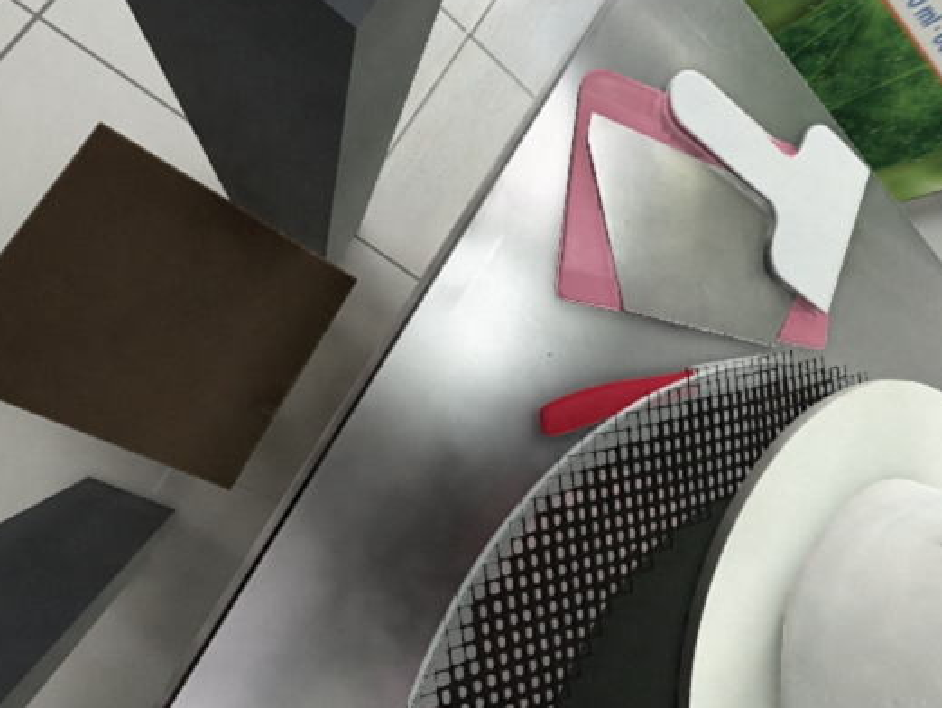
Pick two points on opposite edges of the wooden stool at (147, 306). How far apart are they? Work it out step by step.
Physical size ≈ 25.8 cm
Edges: (73, 429), (216, 193)
Size in the image = √((216 − 73)² + (429 − 193)²) = 276 px
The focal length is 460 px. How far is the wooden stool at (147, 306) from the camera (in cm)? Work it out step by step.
Distance = focal length × physical size / size in the image = 460 × 25.8 / 276 = 43.0 cm
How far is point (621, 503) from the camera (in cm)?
14.3
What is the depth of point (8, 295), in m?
0.404
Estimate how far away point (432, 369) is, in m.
0.217
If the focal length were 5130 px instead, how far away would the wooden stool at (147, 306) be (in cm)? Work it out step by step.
Distance = focal length × physical size / size in the image = 5130 × 25.8 / 276 = 479.5 cm
